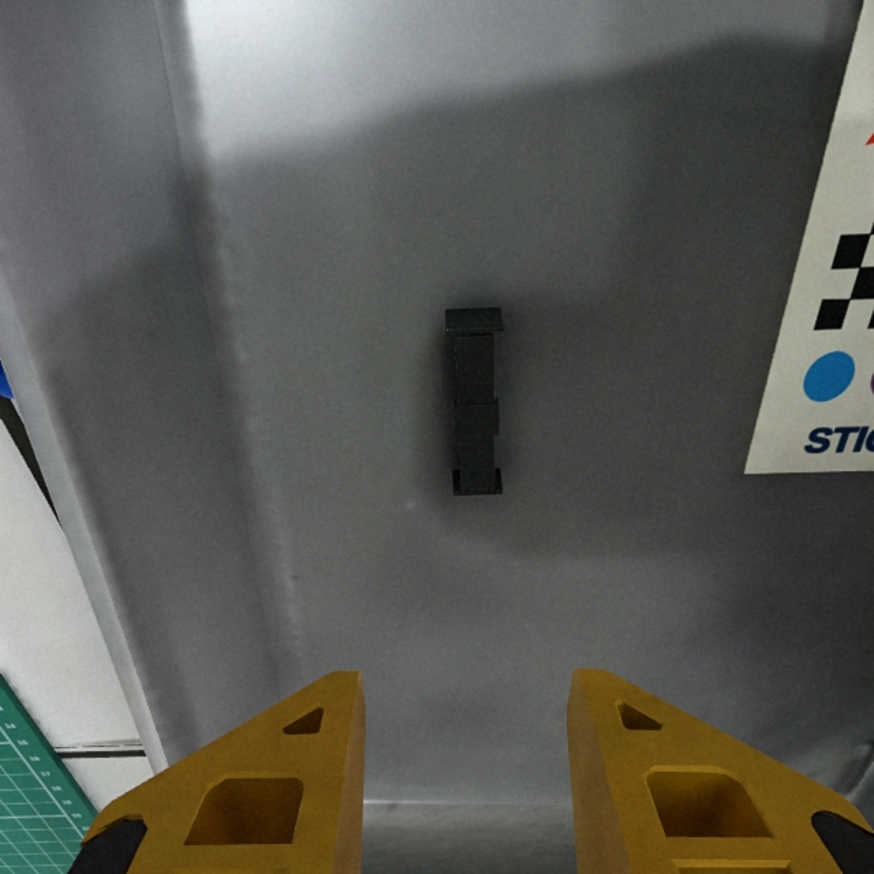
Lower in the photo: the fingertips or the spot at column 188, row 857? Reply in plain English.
The spot at column 188, row 857 is lower in the photo.
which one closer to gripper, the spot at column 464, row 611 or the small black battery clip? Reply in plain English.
The small black battery clip is closer.
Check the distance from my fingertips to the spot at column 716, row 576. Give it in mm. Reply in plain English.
Distance is 119 millimeters.
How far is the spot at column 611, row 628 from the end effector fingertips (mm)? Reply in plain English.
About 119 millimeters from the spot at column 611, row 628.
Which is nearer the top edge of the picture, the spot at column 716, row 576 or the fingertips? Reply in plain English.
The spot at column 716, row 576 is nearer the top of the picture than the fingertips.
